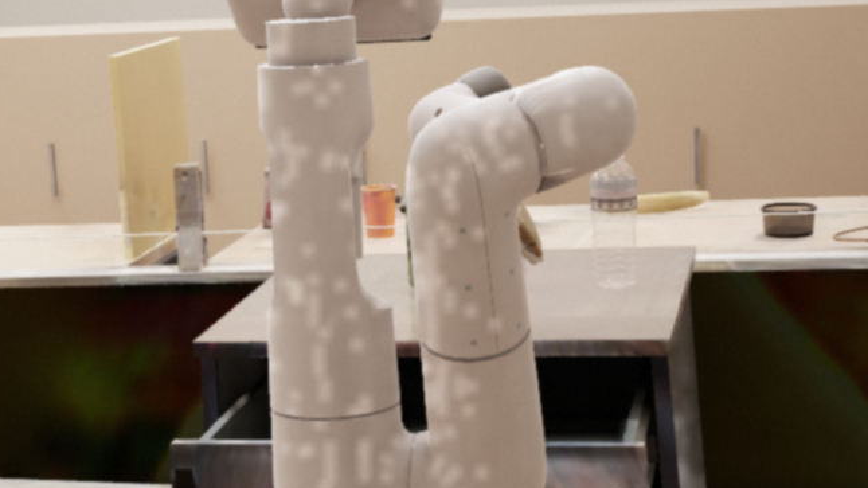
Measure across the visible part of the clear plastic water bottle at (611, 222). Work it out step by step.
Actual span ≈ 5.6 cm
Opposite edges: (592, 222), (635, 222)
Apparent span = 635 - 592 = 43 px
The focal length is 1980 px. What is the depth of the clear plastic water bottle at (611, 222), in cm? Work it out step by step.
Distance = focal length × actual span / apparent span = 1980 × 5.6 / 43 = 257.9 cm
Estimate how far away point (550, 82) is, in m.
1.901
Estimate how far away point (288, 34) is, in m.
2.004
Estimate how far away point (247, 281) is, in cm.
314.5
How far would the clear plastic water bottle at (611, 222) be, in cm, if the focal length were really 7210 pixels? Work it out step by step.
Distance = focal length × actual span / apparent span = 7210 × 5.6 / 43 = 939.0 cm
